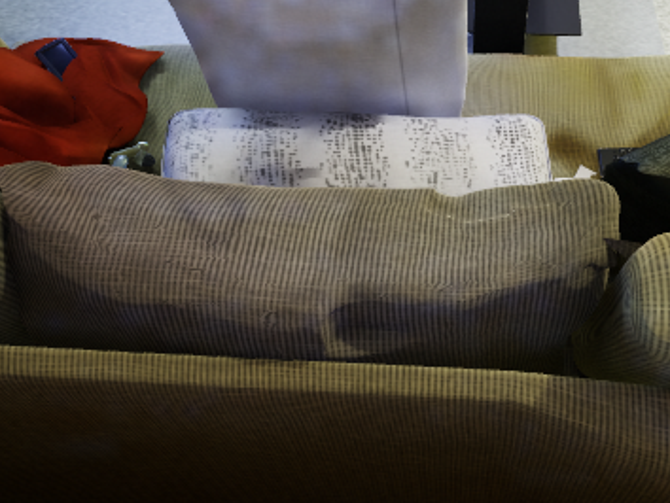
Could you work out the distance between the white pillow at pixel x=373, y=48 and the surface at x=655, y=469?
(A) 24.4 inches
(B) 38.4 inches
A
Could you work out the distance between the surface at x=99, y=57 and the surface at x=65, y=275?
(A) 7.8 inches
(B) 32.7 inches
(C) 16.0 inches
B
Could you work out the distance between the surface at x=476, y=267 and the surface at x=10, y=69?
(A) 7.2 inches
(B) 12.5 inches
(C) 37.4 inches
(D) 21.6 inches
C
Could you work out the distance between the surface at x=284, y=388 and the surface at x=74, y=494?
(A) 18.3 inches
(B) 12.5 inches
A
